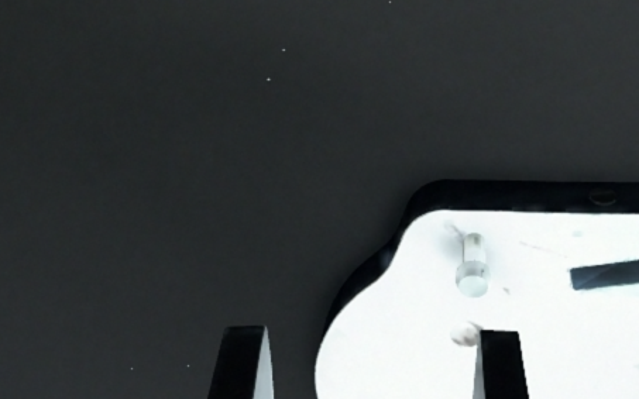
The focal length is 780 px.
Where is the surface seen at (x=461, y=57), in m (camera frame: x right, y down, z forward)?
(0.048, -0.048, 0.255)

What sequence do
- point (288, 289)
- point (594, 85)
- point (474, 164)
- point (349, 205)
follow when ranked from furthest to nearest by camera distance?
point (288, 289), point (349, 205), point (474, 164), point (594, 85)

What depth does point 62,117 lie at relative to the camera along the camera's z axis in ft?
0.98

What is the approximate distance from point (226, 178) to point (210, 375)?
0.11 metres

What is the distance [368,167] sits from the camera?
11.31 inches

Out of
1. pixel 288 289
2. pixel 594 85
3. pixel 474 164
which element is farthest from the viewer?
pixel 288 289

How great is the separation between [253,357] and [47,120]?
0.20 m

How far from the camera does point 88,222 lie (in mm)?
327

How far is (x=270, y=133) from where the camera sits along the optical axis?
11.28 inches

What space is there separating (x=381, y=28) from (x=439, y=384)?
150 mm

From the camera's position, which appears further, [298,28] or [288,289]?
[288,289]

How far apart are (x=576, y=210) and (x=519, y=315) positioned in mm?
51

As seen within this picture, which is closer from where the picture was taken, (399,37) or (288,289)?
(399,37)

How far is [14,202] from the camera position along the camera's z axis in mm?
328

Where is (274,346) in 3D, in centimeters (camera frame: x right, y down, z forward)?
(-2.0, 6.5, 35.1)

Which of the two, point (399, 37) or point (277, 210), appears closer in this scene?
point (399, 37)

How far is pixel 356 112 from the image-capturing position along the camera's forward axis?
27.5 centimetres

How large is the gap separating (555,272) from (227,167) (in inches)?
5.04

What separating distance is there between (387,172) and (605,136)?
3.12 inches

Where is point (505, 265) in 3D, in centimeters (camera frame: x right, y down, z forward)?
(6.7, 2.4, 27.7)

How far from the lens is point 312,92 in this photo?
274 millimetres

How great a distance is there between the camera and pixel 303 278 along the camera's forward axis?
0.33 m

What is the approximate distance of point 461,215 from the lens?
10.54 inches
